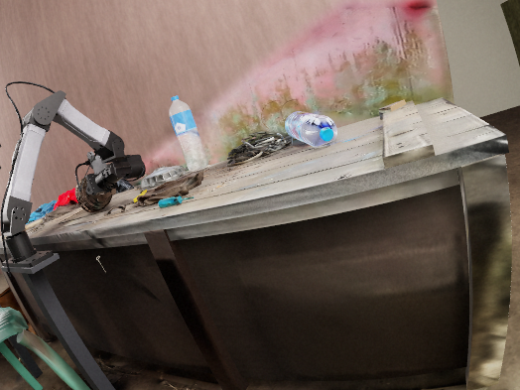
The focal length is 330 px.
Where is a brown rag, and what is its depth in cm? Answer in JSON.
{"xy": [177, 187], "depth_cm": 88.1}
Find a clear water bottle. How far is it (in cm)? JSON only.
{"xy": [180, 120], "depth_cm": 124.3}
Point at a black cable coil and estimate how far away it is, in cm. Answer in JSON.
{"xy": [286, 141], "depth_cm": 106.2}
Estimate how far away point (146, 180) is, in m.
1.24
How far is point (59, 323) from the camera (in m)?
0.65
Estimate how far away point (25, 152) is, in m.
0.70
